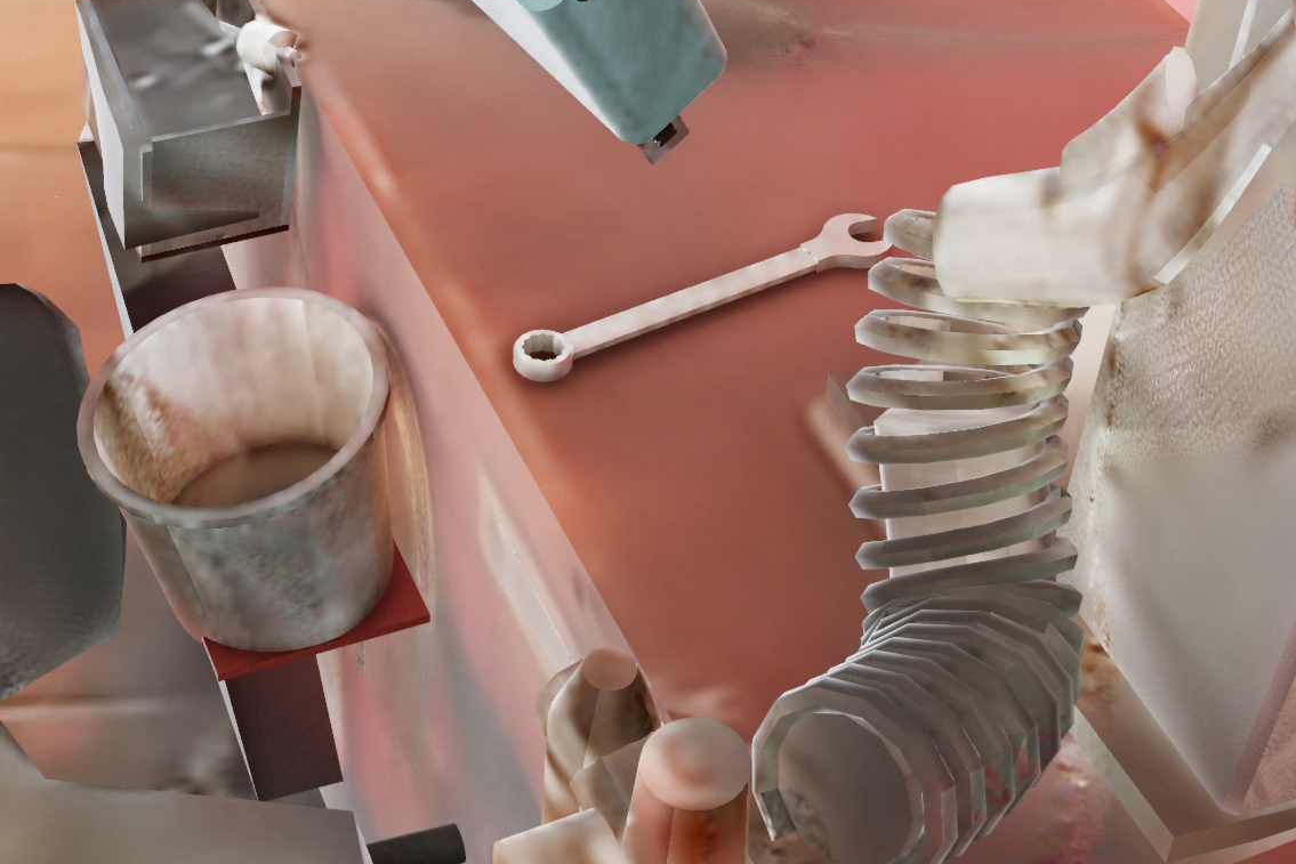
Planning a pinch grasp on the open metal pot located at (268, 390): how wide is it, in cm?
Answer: 11.8 cm
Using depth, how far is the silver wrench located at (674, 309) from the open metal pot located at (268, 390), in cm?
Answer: 22.5 cm
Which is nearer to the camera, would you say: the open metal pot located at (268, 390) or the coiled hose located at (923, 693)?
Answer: The coiled hose
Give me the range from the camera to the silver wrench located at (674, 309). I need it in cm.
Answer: 76.9 cm
